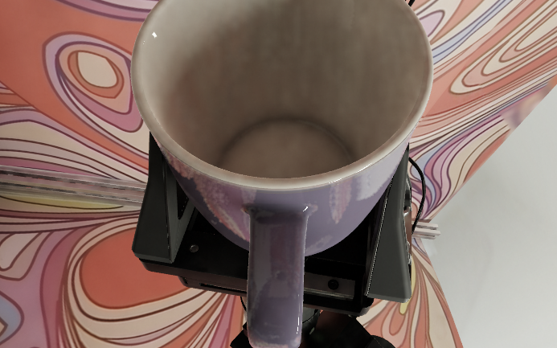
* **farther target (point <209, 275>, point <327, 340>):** point <327, 340>
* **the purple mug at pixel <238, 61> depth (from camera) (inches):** 6.7
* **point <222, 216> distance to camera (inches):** 5.0
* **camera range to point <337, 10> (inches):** 5.8
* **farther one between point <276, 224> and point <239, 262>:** point <239, 262>
